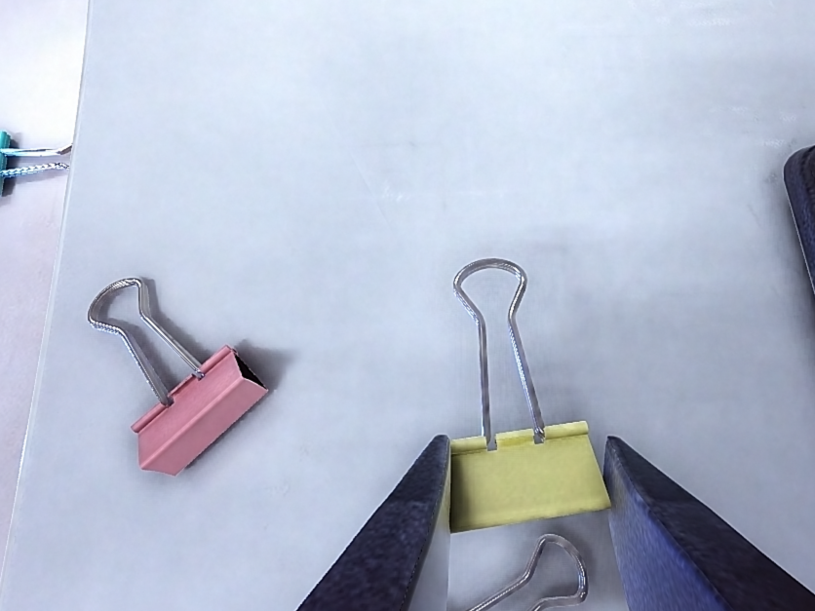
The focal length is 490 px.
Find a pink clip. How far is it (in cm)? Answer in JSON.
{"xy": [223, 386], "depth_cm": 11.0}
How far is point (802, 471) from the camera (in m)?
0.120
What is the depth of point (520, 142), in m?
0.145
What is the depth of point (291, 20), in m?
0.154
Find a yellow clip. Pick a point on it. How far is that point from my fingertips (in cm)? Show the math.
Where the fingertips would meet: pixel (520, 467), depth ≈ 8.8 cm
Yellow clip: pixel (574, 481), depth ≈ 8.2 cm
Ahead = object depth − fingertip depth = 8.2 − 8.8 = -0.6 cm
Right of the fingertips ≈ 0.8 cm
Down from the fingertips ≈ 0.0 cm
Straight-line distance = √(ahead² + right² + down²) = √((-0.6)² + 0.8² + 0.0²) = 1.0 cm
